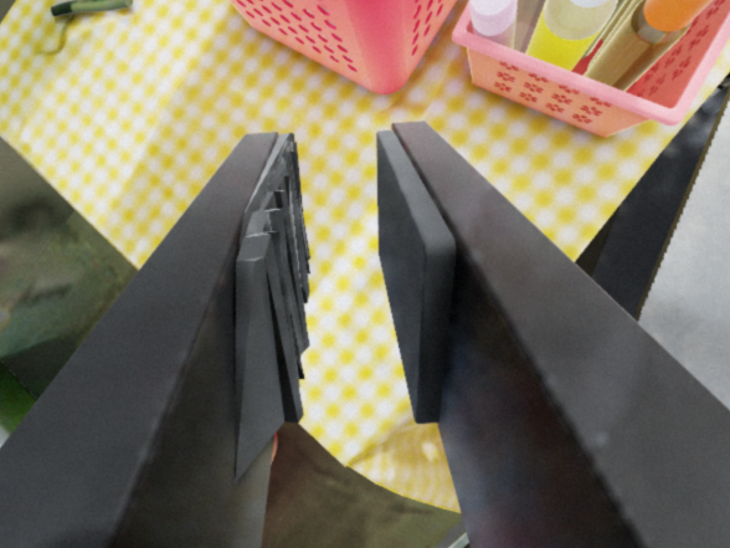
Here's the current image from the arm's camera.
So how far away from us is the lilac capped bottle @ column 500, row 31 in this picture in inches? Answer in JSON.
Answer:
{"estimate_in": 8.9}
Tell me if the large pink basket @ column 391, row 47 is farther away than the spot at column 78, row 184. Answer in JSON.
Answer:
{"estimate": false}
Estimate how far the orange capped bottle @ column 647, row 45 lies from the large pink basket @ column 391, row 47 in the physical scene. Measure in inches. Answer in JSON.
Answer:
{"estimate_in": 5.1}
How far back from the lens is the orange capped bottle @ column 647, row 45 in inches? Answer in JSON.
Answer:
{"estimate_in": 8.0}
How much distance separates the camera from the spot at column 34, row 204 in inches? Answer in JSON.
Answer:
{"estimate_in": 29.8}
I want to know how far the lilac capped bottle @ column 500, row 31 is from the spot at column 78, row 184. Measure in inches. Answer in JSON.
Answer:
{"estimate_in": 14.4}
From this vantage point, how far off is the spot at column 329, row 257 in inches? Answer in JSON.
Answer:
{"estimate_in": 12.7}
